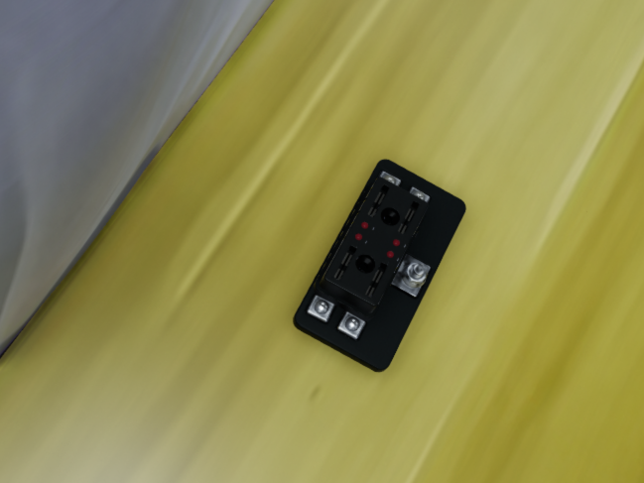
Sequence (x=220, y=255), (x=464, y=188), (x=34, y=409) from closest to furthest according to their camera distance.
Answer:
(x=34, y=409) < (x=220, y=255) < (x=464, y=188)

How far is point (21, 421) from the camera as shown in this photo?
0.51 metres

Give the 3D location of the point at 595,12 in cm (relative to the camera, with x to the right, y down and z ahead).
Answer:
(15.4, -12.9, 65.1)

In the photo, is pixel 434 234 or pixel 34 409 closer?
pixel 34 409

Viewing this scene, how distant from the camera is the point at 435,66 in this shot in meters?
0.62

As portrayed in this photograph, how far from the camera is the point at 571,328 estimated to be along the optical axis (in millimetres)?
576

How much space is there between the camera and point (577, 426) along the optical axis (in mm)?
558

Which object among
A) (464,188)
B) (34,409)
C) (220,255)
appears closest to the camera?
(34,409)

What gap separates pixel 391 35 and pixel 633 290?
0.18 metres

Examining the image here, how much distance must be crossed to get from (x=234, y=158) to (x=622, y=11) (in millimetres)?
246

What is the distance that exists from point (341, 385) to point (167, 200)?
0.12 metres

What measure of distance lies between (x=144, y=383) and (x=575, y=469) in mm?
207

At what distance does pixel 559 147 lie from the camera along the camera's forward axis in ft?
2.01

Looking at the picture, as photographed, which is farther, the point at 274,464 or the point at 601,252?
the point at 601,252

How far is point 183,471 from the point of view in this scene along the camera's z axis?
1.683 ft

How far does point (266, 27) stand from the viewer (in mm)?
604

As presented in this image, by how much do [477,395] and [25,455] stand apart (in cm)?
21.0

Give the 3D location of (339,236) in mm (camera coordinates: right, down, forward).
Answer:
(9, -2, 563)

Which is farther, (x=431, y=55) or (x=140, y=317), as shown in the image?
(x=431, y=55)

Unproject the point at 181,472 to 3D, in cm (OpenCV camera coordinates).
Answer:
(-6.2, 10.2, 51.3)

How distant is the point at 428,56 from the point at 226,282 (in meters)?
0.17

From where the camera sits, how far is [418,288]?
561 millimetres

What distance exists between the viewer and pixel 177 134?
572 millimetres
